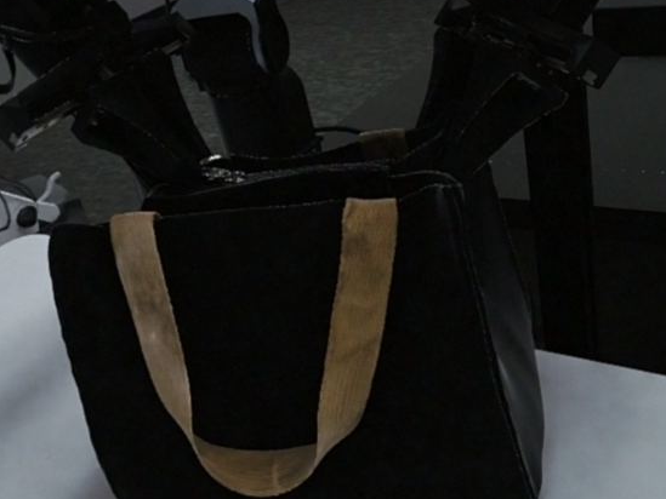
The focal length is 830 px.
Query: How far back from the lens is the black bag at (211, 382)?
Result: The distance between the lens and the black bag at (211, 382) is 45.8 centimetres.
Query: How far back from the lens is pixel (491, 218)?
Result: The distance between the lens and pixel (491, 218) is 50.5 centimetres.
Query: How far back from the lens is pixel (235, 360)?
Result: The distance between the lens and pixel (235, 360) is 45.5 centimetres.
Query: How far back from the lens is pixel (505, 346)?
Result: The distance between the lens and pixel (505, 346) is 48.2 centimetres.
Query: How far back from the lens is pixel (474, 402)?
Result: The distance between the lens and pixel (474, 402) is 41.5 centimetres.
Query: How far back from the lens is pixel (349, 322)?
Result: The distance between the lens and pixel (349, 322) is 41.8 centimetres.
